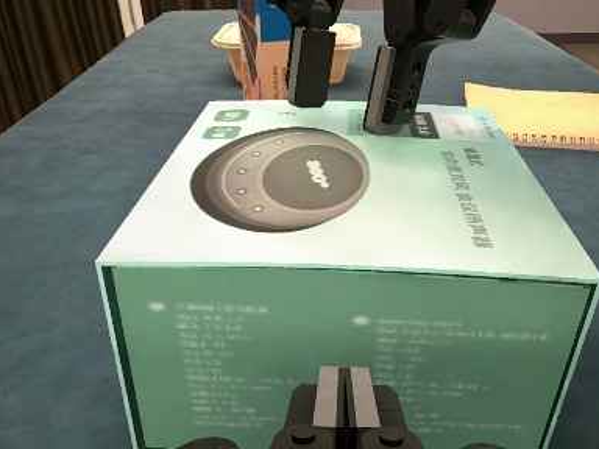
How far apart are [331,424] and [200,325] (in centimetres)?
8.3

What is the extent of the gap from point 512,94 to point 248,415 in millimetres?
519

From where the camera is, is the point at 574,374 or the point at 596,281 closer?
the point at 596,281

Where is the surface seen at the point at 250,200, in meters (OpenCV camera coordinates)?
(-0.019, -0.009, 0.204)

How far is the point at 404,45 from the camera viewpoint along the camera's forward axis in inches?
8.48

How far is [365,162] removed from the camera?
23.0 centimetres

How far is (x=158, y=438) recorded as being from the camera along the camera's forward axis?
0.219m

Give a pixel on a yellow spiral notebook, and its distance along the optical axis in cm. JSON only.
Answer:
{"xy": [571, 111], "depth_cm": 55.0}

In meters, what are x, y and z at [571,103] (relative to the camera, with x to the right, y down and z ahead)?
(0.299, -0.133, 0.571)

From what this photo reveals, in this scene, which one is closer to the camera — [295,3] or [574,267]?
[574,267]

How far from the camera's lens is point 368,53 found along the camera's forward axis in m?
0.805

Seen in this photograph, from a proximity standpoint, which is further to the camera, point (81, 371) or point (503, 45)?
point (503, 45)

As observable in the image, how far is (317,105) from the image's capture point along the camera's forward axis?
27.2cm

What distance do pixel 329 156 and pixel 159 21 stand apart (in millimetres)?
932

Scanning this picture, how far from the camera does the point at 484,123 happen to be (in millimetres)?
276

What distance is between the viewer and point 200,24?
3.330ft

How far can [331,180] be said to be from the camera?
8.52 inches

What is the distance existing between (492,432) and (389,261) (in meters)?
0.090
